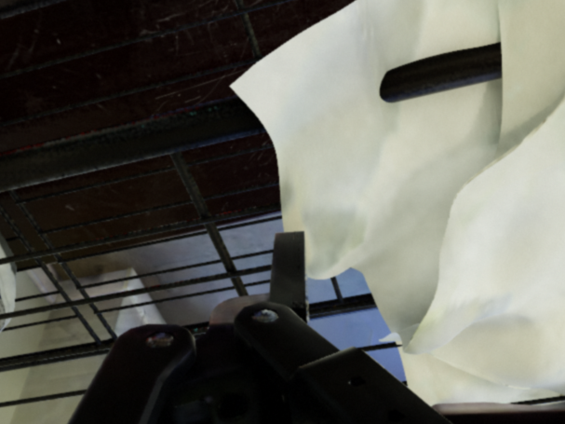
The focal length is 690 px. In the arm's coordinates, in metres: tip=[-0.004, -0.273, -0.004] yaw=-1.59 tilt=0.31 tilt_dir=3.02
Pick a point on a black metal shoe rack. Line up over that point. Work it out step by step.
Black metal shoe rack: pixel (135, 137)
Spot straight below the gripper: (410, 113)
Error right in the picture ≈ -0.089 m
Error up in the picture ≈ -0.006 m
Picture right, in the arm's axes = (cos(yaw), sin(yaw)) = (cos(-1.59), sin(-1.59)) = (-0.019, -1.000)
Picture up, in the arm's axes = (-sin(yaw), cos(yaw)) = (1.000, -0.019)
Move = error right × picture right + error up × picture up = -0.089 × (-0.019, -1.000) + (-0.006) × (1.000, -0.019) = (-0.004, 0.089) m
New position = tip + move = (-0.004, -0.273) + (-0.004, 0.089) = (-0.008, -0.184) m
Distance to move = √((-0.004)² + 0.089²) = 0.089 m
Lined up before moving (within 0.02 m)? 0.089 ≥ 0.02, so no
